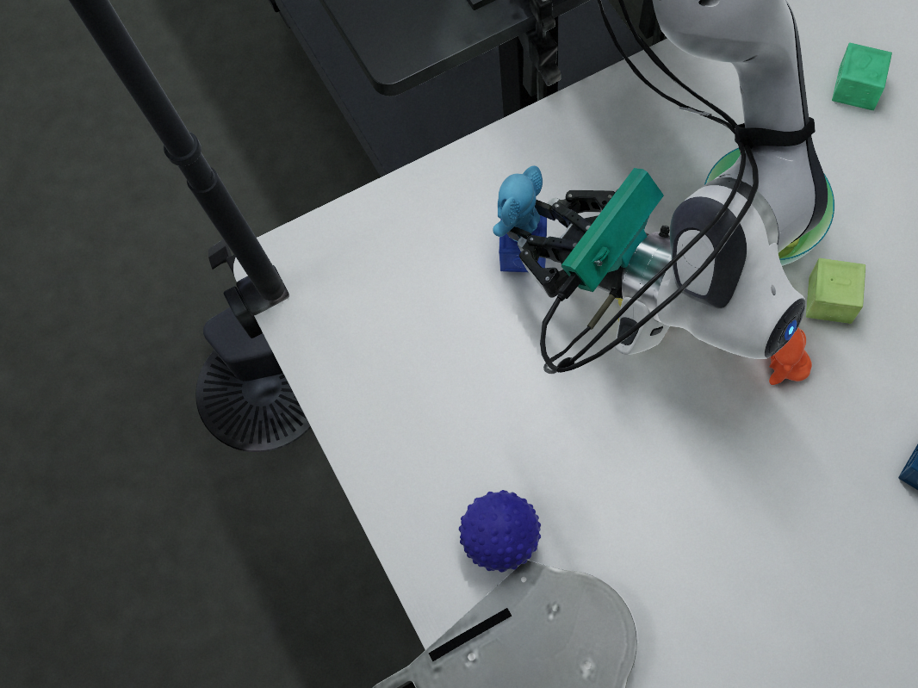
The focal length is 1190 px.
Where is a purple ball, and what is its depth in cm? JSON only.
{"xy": [489, 542], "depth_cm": 122.5}
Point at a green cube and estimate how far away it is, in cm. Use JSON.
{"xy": [854, 79], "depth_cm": 144.6}
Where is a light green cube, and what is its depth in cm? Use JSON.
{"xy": [844, 284], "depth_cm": 135.3}
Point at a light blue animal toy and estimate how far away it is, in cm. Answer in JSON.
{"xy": [512, 199], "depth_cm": 127.4}
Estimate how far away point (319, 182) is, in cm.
228.9
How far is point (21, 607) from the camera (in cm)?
201.0
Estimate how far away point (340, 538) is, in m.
2.050
